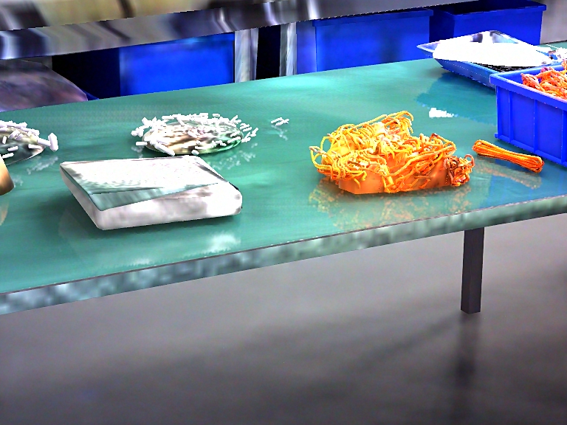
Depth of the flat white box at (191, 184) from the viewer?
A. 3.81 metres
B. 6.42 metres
A
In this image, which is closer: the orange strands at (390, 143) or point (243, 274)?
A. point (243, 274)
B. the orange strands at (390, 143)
B
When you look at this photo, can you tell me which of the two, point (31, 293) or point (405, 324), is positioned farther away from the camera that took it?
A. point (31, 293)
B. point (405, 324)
B
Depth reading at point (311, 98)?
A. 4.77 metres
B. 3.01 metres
A
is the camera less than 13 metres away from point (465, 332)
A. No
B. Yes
B
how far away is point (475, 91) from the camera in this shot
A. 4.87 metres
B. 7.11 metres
A
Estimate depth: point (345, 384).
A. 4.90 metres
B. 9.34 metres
A
